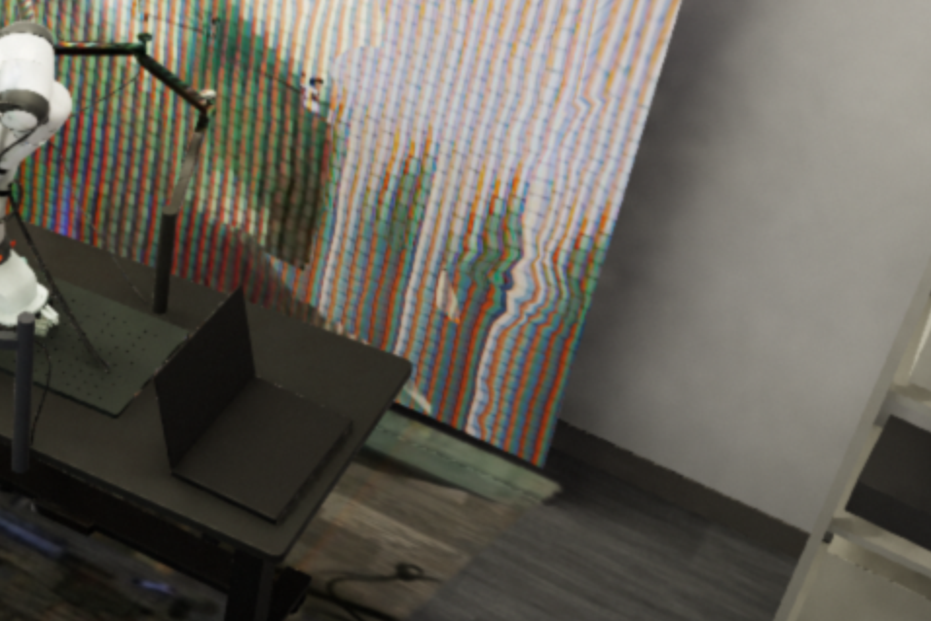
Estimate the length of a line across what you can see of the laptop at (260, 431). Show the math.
Actual size: about 38.0 cm
Edges: (175, 351), (310, 478)
Size in the image = sqrt((310 - 175)^2 + (478 - 351)^2) = 185 px
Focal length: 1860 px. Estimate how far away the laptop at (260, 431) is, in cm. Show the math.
Distance = focal length * actual size / size in the image = 1860 * 38.0 / 185 = 382.1 cm
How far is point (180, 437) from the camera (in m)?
3.684
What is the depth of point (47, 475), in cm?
448.4
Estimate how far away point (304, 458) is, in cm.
376.7
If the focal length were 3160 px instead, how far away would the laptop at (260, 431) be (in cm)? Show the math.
Distance = focal length * actual size / size in the image = 3160 * 38.0 / 185 = 649.1 cm
